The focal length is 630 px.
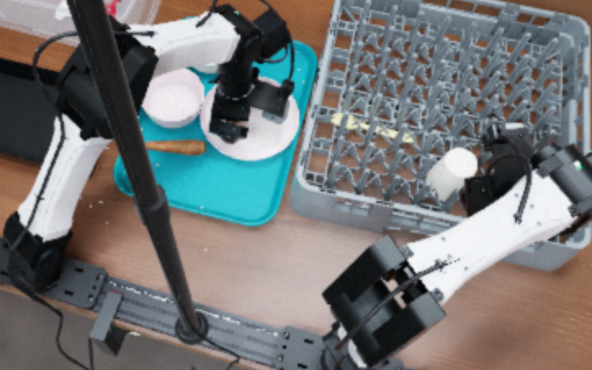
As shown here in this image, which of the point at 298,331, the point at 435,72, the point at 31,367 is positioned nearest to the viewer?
the point at 298,331

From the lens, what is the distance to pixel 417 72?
1266 mm

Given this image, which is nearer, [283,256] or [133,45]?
[133,45]

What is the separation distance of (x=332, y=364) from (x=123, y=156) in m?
0.563

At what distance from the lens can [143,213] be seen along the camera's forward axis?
57.3cm

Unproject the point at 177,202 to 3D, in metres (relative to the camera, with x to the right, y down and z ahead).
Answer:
(-0.211, 0.031, 1.110)

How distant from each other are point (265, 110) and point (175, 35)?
29.1 centimetres

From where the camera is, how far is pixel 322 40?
1302 mm

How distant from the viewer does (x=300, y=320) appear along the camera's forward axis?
1.047m

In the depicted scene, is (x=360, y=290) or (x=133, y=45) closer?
(x=360, y=290)

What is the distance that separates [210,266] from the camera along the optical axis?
42.19 inches

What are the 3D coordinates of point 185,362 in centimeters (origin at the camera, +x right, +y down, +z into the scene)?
(-30.5, 48.9, 172.2)

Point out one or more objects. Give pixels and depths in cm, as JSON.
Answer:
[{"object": "orange brown carrot", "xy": [162, 146], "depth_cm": 113.4}, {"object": "grey dishwasher rack", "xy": [560, 30], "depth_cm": 128.3}]

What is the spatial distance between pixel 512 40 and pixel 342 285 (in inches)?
35.16

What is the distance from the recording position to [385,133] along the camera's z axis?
1189 mm

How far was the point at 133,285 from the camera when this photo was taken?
1.023 metres

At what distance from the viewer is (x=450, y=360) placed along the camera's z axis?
41.06 inches

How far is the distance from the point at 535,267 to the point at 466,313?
0.511 ft
